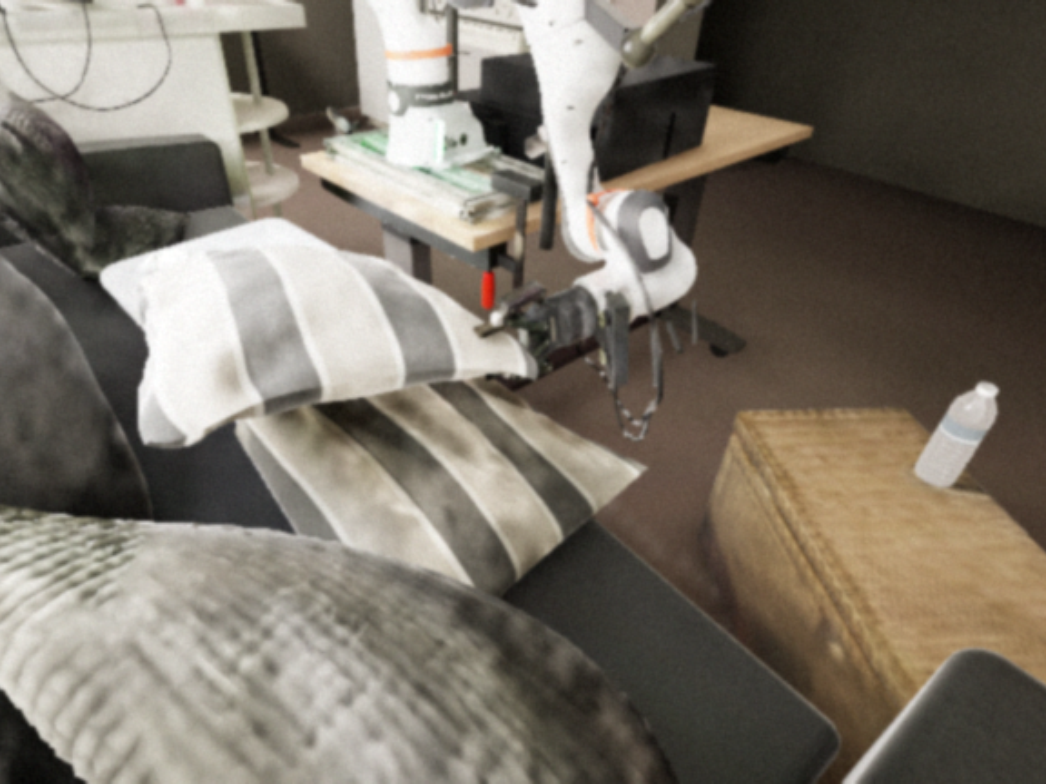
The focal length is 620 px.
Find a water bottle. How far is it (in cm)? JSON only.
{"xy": [954, 447], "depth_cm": 103.5}
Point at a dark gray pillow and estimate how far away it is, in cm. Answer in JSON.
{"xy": [86, 240], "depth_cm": 129.9}
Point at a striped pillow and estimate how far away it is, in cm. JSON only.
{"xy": [222, 316], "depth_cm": 71.0}
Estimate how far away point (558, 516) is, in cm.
82.2
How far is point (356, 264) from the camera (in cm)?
86.3
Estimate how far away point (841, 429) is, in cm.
121.2
